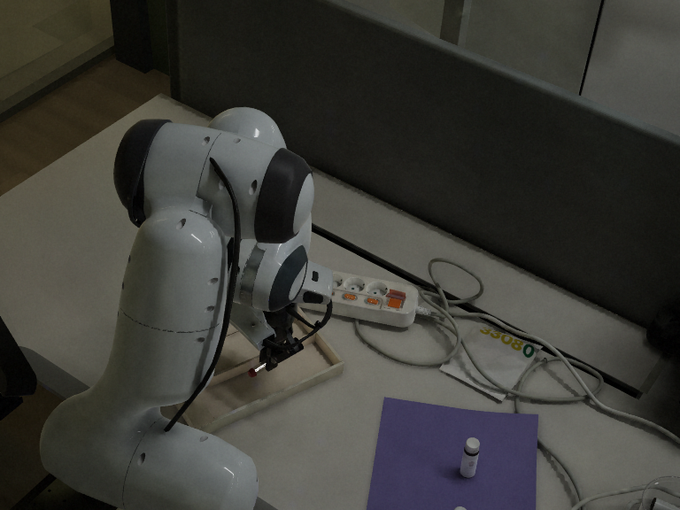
(1) If you measured straight from the power strip cord located at 459,339 to the white cables located at 648,422 with a ruler, what would you get?
A) 1.8 m B) 1.0 m C) 0.6 m D) 0.3 m
Solution: D
(2) Hey, which is nearer the camera, pixel 386,189 or the small bottle located at 468,462?
A) pixel 386,189 B) the small bottle located at 468,462
Solution: B
(3) Next, the distance between the small bottle located at 468,462 and the white power strip located at 388,308.
A) 1.2 m B) 0.8 m C) 0.5 m D) 0.3 m
Solution: D
(4) What distance is pixel 557,253 from the camera at?
A) 10.5 m B) 3.5 m C) 2.0 m D) 6.0 m
Solution: C
(5) what is distance of pixel 526,381 to the camera
A) 0.9 m B) 8.7 m C) 1.9 m D) 4.0 m
Solution: C
